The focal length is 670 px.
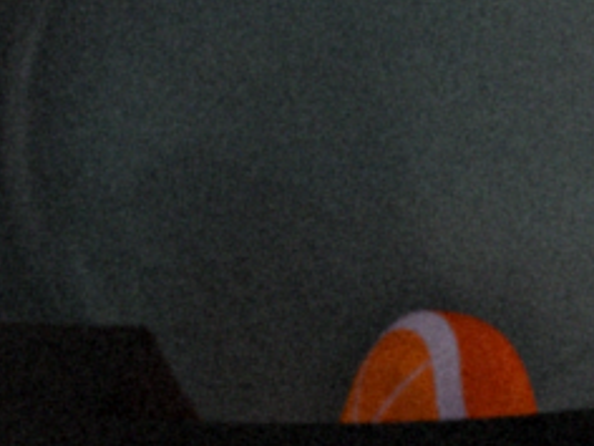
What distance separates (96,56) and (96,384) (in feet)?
0.528

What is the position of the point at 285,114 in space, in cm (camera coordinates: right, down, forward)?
(-0.3, -2.9, 18.1)

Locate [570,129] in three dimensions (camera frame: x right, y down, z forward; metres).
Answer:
(0.073, -0.025, 0.166)

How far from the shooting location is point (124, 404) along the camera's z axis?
0.051 m

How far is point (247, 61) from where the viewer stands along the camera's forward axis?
0.183 meters

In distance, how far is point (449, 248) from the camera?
173 millimetres

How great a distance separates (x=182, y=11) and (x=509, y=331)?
12.9 cm

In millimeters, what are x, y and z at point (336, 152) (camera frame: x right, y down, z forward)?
(10, -19, 178)

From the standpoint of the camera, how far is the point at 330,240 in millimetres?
179

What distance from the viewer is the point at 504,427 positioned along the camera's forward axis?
39 mm

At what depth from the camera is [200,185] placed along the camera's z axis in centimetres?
18.6

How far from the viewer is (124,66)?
190 mm

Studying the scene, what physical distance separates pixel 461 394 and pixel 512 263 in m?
0.055

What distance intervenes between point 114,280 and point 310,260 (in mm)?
59

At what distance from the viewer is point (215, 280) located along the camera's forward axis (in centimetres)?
18.5

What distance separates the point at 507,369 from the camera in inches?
5.29

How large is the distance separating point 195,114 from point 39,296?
70 mm
